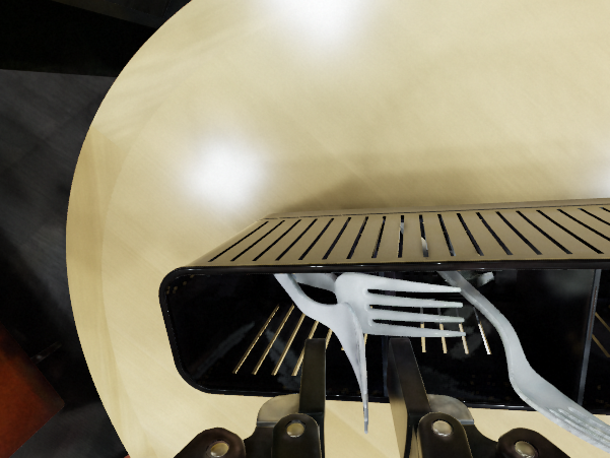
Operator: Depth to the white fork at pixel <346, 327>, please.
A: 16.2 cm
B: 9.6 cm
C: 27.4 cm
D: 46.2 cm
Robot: A: 16.2 cm
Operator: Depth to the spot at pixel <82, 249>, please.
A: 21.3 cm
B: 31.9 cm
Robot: B: 31.9 cm
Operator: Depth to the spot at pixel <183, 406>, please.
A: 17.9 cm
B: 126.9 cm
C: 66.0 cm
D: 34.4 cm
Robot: D: 34.4 cm
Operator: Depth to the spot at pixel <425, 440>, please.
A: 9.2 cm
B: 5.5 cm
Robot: A: 9.2 cm
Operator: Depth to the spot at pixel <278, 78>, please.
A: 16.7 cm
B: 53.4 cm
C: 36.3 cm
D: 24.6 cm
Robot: D: 24.6 cm
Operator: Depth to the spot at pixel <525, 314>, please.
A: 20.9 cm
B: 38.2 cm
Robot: A: 20.9 cm
